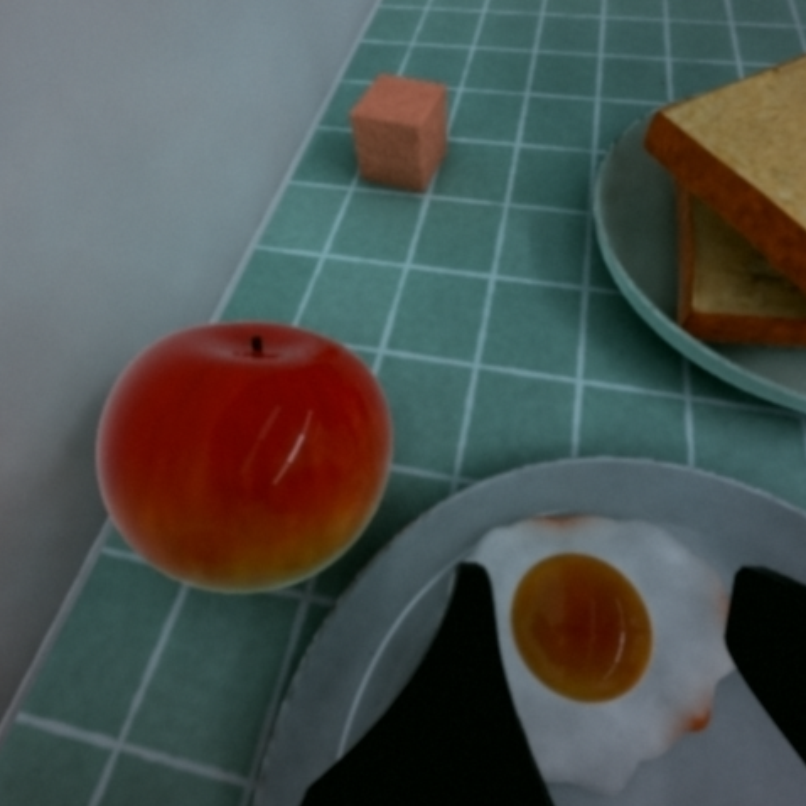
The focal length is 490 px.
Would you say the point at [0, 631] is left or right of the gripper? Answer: left
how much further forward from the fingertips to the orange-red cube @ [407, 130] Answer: 139 mm
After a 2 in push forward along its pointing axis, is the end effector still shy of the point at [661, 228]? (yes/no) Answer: yes
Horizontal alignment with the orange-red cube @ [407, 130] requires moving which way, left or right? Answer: left
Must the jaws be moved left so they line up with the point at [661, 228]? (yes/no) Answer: no
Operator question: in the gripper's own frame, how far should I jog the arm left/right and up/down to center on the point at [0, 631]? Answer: 162 mm left, 27 mm down
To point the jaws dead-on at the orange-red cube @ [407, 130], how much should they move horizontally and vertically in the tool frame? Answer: 50 mm left, 136 mm up
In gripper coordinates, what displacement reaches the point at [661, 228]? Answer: 63 mm right, 94 mm up, 133 mm forward
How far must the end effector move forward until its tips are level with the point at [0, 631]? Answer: 22 mm
